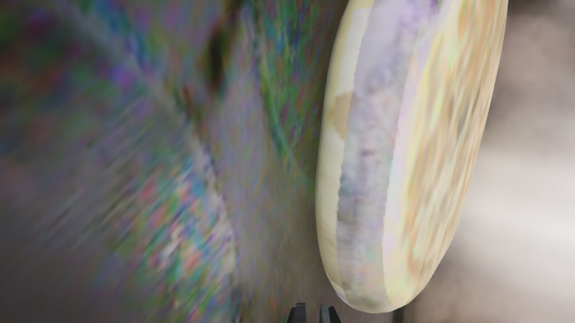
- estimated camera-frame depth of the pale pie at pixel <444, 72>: 4.8 in.
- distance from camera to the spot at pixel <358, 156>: 4.3 in.
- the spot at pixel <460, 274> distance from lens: 9.6 in.
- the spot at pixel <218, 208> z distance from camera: 3.8 in.
